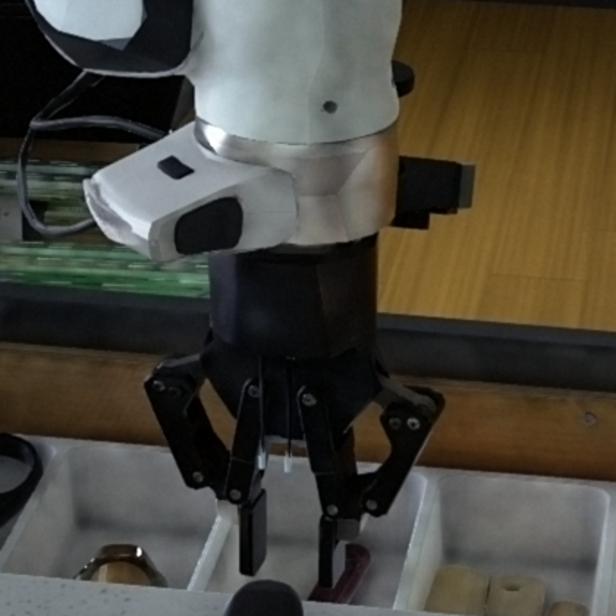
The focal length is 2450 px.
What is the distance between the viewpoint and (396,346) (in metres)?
1.231

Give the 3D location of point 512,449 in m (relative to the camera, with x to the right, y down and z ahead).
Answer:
(0.103, 0.071, 1.227)

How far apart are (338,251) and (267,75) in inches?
3.63

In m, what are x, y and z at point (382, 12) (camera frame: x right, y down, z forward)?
(0.031, -0.122, 1.010)

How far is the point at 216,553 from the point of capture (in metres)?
1.154

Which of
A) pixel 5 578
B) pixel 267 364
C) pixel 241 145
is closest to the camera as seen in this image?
pixel 5 578

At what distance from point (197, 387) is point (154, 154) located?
122mm

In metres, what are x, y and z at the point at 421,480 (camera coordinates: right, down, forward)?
(0.057, 0.086, 1.226)

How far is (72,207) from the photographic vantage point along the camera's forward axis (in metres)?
1.614

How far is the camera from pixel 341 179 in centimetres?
102.7

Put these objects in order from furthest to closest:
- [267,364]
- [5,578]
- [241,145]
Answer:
[267,364] → [241,145] → [5,578]

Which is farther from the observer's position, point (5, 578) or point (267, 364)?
point (267, 364)

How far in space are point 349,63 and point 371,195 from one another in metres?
0.061

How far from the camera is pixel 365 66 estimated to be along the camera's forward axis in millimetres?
1018

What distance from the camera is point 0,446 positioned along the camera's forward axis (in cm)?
124.8

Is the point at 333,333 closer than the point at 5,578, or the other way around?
the point at 5,578

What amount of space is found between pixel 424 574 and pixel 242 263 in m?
0.206

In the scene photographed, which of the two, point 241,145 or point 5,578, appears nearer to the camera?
point 5,578

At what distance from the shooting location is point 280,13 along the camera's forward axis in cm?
99.4

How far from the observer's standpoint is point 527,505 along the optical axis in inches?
48.26

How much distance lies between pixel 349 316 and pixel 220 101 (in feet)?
0.365

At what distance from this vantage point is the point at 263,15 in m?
0.996

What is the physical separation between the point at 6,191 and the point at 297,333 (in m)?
0.580
